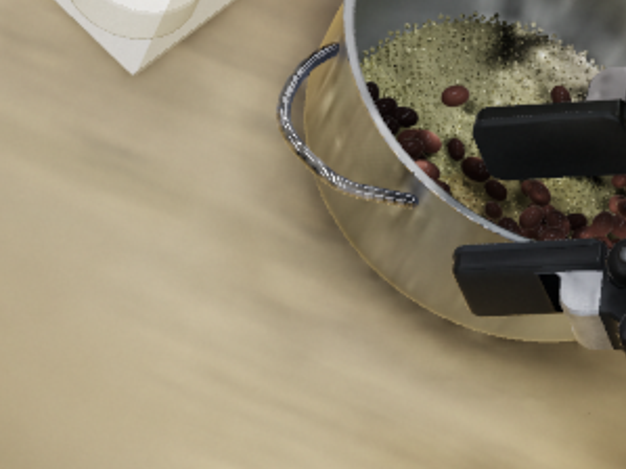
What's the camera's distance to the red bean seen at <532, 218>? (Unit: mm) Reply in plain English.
Looks like 1069 mm.
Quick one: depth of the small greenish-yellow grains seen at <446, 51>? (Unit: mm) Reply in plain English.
It's about 1099 mm away.
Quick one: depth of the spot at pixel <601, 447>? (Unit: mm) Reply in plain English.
1055 mm, roughly.
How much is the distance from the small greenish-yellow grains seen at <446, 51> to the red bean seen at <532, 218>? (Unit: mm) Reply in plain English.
Somewhere around 58 mm.
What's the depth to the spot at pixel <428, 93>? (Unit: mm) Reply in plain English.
Roughly 1089 mm from the viewpoint.
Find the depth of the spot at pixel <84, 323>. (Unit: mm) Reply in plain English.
Roughly 1029 mm.
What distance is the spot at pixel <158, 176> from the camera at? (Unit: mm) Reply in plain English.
It's 1058 mm away.
